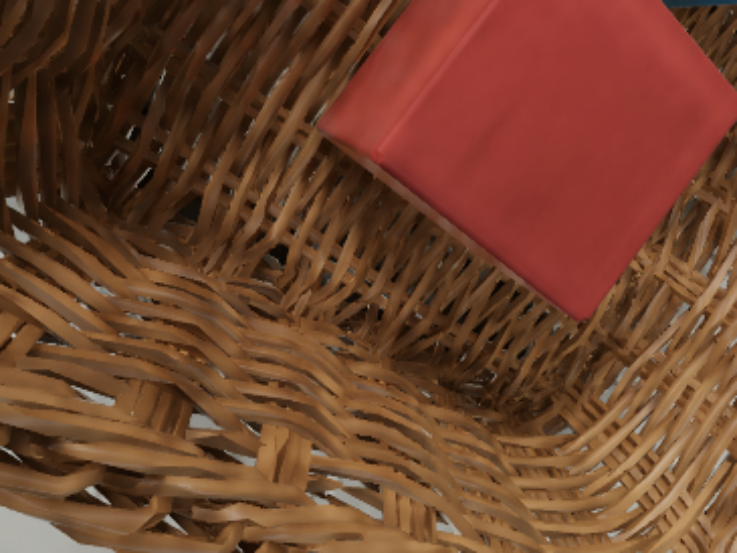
Query: 6.7 cm — is the red cube @ (554,33) closer than that to the camera? Yes or no?
Result: No.
Query: Which of these is closer to the viewer: the point at (630,146) or the point at (211,214)?
Result: The point at (630,146) sits closer.
Query: More than 27 cm between the camera and the point at (19,112)? Yes or no?
Result: No.
